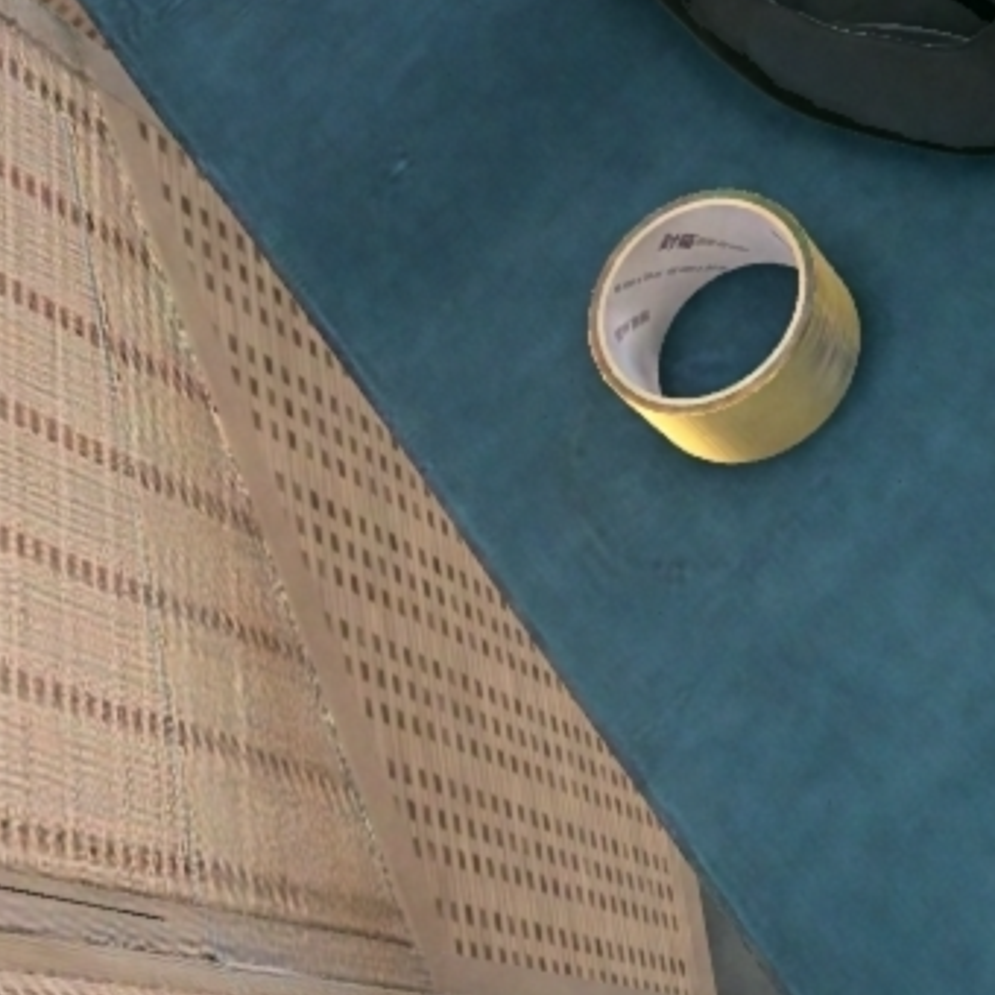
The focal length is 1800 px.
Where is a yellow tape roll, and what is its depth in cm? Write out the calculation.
Location: (680, 229)
Edges: (630, 231), (822, 422)
Size in the image = √((822 - 630)² + (422 - 231)²) = 271 px
Physical size ≈ 10.1 cm
Distance from the camera = focal length × physical size / size in the image = 1800 × 10.1 / 271 = 67.1 cm
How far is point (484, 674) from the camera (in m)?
1.170
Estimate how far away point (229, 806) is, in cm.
87.7
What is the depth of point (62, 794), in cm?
77.3
